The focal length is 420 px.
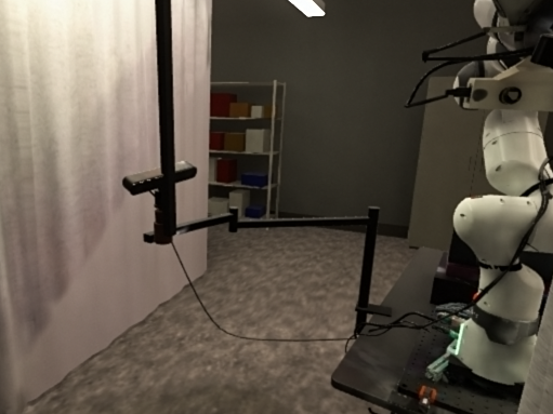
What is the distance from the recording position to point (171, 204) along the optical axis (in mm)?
873

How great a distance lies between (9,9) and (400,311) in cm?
184.1

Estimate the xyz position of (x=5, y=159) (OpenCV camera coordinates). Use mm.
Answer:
(-1139, -200, 1559)

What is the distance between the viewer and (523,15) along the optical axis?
551 millimetres

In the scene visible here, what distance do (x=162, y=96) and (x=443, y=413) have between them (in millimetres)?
865

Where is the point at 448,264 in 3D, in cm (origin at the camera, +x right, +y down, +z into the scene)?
(51.8, 18.5, 144.2)

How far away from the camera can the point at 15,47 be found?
1565 mm

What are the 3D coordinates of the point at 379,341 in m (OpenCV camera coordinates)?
(0.256, 0.366, 1.188)

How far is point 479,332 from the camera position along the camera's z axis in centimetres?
99.0

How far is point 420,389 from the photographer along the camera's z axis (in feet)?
3.191

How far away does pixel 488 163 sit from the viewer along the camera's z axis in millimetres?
1026

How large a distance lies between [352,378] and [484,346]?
0.942 ft

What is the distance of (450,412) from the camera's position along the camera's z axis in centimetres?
93.1

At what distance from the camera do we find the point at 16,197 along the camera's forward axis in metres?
1.621

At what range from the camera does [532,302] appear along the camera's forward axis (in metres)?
0.943
